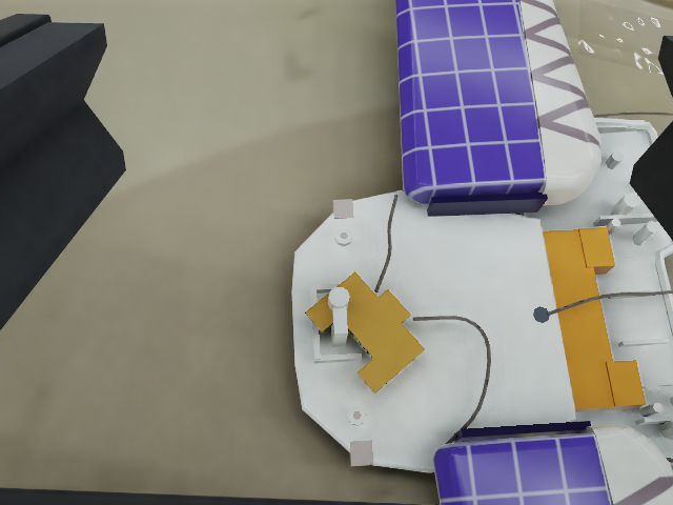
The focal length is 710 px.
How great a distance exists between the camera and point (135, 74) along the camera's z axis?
0.208 m

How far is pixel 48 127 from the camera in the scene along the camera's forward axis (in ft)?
0.292

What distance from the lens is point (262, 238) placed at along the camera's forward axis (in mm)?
194

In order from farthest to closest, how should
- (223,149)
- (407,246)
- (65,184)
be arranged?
1. (223,149)
2. (407,246)
3. (65,184)

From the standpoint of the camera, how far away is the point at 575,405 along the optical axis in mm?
168

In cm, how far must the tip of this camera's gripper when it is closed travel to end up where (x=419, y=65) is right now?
8.4

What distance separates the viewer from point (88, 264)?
0.186 metres

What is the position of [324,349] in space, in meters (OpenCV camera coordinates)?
(-0.003, 0.023, 0.168)

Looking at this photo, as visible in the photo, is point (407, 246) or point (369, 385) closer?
point (369, 385)

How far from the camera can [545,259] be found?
7.09 inches

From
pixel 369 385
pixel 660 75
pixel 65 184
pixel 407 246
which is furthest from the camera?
pixel 660 75

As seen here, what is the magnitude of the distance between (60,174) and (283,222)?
0.110 m

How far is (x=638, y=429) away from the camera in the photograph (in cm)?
17.2

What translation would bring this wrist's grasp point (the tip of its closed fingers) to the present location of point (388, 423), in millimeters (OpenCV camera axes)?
(6, 65, 54)

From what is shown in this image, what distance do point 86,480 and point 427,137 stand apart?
0.381 feet

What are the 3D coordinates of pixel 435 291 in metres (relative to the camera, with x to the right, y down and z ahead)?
(0.024, 0.010, 0.174)

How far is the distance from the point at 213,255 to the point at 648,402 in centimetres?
11.7

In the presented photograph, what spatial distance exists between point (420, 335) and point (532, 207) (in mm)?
45

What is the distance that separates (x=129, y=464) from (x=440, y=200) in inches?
3.84

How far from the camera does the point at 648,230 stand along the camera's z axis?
0.184 m

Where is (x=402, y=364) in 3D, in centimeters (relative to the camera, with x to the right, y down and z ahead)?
(1.5, 2.5, 15.8)

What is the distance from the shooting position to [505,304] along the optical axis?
0.175 metres

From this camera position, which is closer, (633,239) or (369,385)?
(369,385)

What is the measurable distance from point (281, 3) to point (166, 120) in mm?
55

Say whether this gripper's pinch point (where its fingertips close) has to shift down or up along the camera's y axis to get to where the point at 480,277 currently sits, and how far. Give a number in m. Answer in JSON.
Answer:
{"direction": "down", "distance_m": 0.032}

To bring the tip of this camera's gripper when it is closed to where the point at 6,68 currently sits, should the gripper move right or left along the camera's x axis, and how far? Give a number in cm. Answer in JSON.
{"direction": "left", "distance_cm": 4.1}

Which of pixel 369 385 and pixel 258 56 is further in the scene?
pixel 258 56
